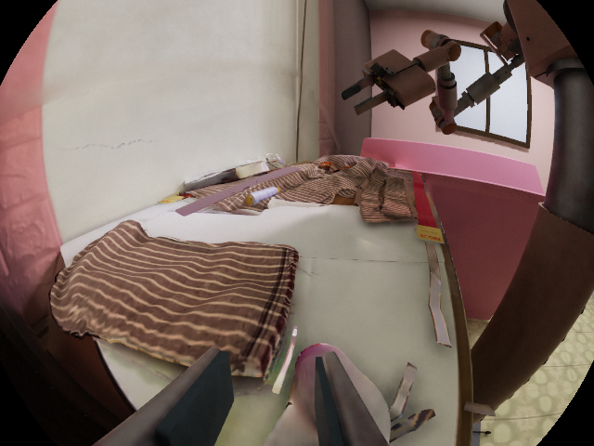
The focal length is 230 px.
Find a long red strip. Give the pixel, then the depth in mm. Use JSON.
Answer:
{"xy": [426, 225], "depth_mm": 252}

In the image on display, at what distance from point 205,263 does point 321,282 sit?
96 millimetres

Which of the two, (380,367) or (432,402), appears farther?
(380,367)

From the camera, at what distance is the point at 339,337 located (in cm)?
11.1

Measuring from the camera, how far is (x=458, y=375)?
0.247 feet

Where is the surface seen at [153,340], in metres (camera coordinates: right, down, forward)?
(-0.077, 0.063, 0.093)

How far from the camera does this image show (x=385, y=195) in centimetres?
37.9

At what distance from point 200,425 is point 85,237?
0.329 meters

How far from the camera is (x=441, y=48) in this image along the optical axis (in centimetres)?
31.1

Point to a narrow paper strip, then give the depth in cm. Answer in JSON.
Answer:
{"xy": [444, 336], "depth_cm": 9.3}

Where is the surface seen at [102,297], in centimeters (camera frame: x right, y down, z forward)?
(-13.6, 5.2, 11.0)

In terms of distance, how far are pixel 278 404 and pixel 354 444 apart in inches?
2.66

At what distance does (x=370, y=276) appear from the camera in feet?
0.537

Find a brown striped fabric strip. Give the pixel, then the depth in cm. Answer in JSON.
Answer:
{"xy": [373, 199], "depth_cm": 35.5}

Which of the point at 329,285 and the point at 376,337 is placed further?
the point at 329,285

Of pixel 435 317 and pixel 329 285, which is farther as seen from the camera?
pixel 329 285

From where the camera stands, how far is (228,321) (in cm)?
10.6

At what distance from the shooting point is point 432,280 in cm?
15.0

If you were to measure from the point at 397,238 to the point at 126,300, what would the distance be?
0.247m

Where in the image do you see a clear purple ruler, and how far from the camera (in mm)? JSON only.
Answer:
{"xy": [201, 203], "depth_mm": 312}

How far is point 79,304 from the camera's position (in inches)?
4.04
